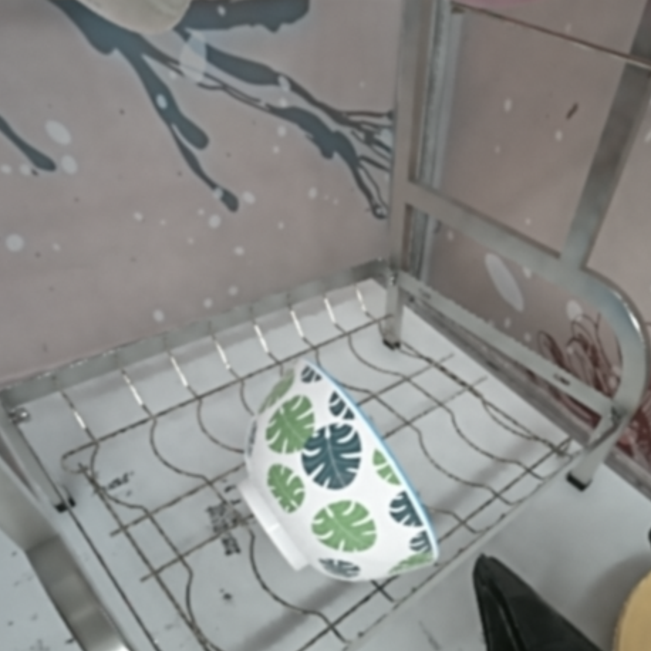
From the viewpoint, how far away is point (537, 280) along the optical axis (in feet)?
1.57

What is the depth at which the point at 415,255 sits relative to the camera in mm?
628

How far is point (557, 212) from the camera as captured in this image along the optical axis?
1.450ft

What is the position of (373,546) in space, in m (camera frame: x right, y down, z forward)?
(0.022, 0.091, 0.180)

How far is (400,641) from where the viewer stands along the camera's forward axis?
0.24m

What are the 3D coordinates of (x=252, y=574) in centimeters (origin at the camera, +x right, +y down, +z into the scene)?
(-4.4, 16.3, 29.1)

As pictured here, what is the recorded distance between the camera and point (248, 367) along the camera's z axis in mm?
469

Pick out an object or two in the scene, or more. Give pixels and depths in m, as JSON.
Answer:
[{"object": "leaf-patterned container", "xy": [326, 444], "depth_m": 0.186}]

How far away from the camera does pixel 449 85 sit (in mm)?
532

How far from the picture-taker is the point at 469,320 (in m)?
0.39

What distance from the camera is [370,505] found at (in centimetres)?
17.7
